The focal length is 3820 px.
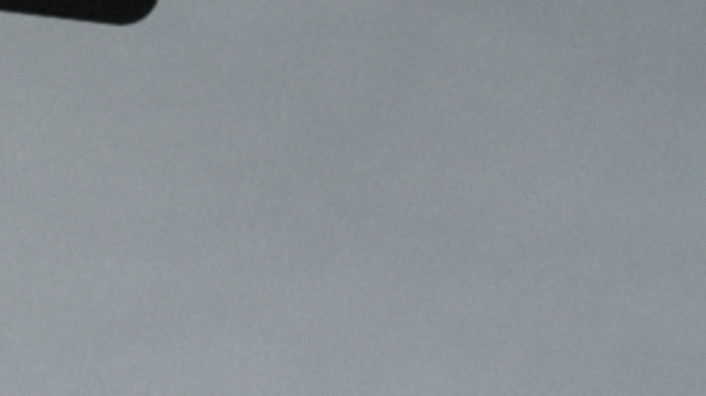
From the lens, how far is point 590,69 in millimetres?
476

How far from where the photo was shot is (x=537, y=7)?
0.48m

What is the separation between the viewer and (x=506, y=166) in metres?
0.46

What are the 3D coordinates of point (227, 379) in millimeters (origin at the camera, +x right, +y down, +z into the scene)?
(-14, 20, 420)

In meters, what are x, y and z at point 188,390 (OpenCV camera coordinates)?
(-0.018, 0.021, 0.417)

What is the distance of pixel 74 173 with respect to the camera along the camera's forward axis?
1.457 ft

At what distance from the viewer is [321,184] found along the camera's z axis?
1.475 feet

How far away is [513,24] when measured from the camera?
481 millimetres

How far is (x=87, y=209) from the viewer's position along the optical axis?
439 mm

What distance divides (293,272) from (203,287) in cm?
1.1

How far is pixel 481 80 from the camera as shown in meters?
0.47

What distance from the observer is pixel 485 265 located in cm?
44.3

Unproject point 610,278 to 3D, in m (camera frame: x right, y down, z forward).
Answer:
(0.030, 0.009, 0.444)
